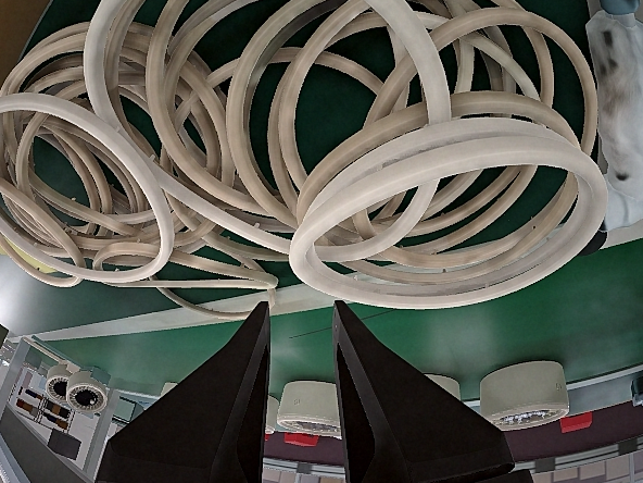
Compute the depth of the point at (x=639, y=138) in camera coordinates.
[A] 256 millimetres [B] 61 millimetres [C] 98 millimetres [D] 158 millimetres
C
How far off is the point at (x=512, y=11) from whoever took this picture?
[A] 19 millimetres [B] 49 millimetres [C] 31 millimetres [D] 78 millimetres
D
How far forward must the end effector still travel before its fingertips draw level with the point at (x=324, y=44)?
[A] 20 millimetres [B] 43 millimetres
B
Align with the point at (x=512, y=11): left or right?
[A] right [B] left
A
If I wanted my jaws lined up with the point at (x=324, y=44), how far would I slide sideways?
right by 9 millimetres
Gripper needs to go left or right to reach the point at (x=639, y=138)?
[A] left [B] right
B
